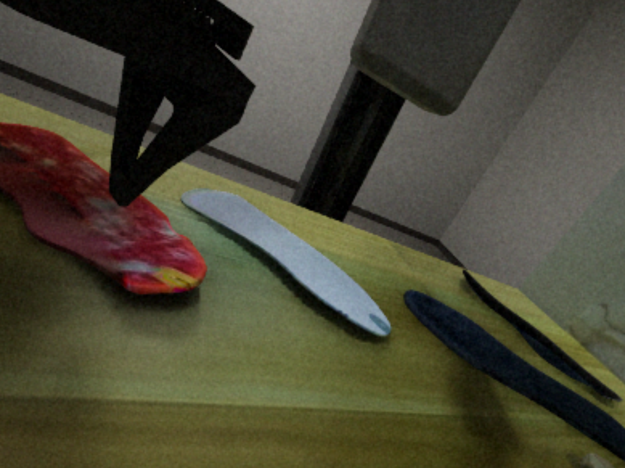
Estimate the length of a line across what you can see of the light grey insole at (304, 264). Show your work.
True span ~ 22.9 cm
Edges: (196, 189), (390, 325)
Apparent span = sqrt((390 - 196)**2 + (325 - 189)**2) = 237 px
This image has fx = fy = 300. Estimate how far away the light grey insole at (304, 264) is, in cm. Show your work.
Depth = focal length * true span / apparent span = 300 * 22.9 / 237 = 29.0 cm
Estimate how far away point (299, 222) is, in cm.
37.0
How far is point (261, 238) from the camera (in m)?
0.268
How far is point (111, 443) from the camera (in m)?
0.111
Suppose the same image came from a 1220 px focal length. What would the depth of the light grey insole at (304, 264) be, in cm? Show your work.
Depth = focal length * true span / apparent span = 1220 * 22.9 / 237 = 117.9 cm
